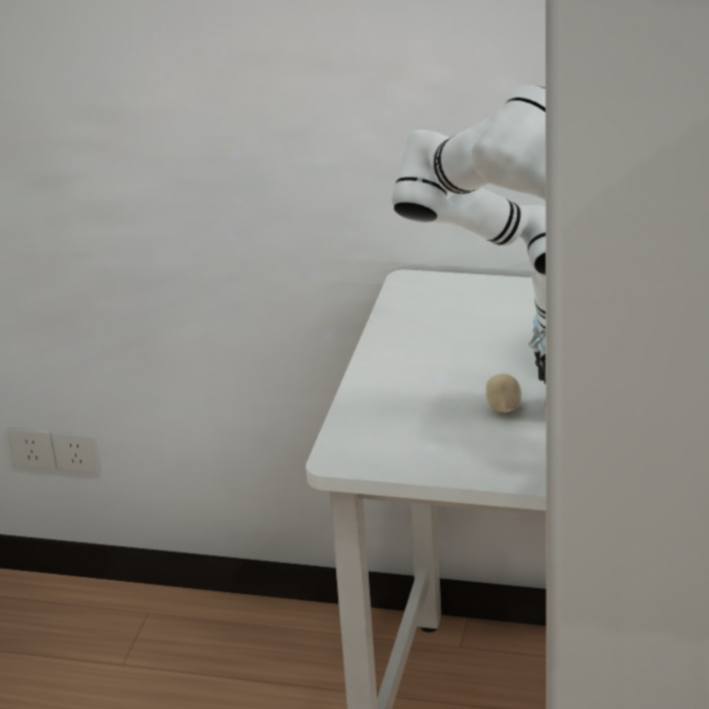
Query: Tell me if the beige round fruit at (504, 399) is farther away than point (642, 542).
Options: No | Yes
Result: Yes
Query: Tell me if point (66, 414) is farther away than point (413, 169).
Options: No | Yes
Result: Yes
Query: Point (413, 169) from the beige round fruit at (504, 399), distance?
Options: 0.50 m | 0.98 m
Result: 0.50 m
